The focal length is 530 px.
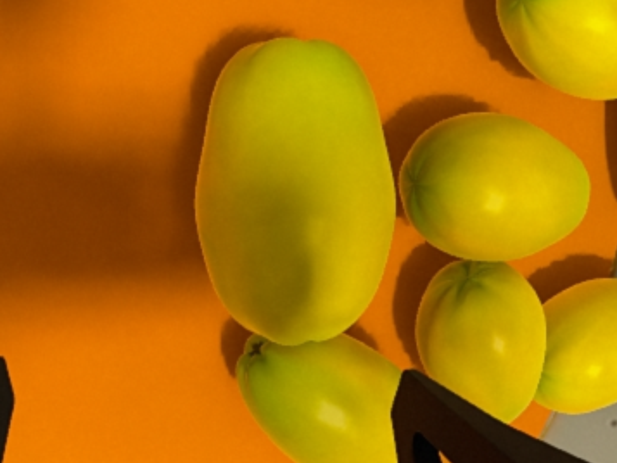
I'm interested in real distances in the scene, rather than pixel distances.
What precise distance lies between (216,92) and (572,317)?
0.23m

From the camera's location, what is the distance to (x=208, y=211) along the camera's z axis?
165 millimetres

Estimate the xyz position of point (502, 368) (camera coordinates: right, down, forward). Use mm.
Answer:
(88, 59, 222)

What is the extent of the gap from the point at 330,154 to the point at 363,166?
0.01 metres

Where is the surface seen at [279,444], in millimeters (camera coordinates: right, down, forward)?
(-10, 88, 208)

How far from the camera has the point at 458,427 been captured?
88 mm

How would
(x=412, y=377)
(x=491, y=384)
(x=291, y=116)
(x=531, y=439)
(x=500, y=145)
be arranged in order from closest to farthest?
(x=531, y=439) → (x=412, y=377) → (x=291, y=116) → (x=500, y=145) → (x=491, y=384)

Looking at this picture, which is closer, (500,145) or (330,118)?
(330,118)

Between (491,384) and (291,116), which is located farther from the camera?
(491,384)

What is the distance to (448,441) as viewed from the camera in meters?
0.09

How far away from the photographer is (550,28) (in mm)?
197

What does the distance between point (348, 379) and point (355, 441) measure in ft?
0.09

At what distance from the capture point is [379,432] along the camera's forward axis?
203mm

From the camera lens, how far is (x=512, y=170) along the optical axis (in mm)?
195

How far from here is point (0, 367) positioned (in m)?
0.10

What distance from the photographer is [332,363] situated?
0.659ft
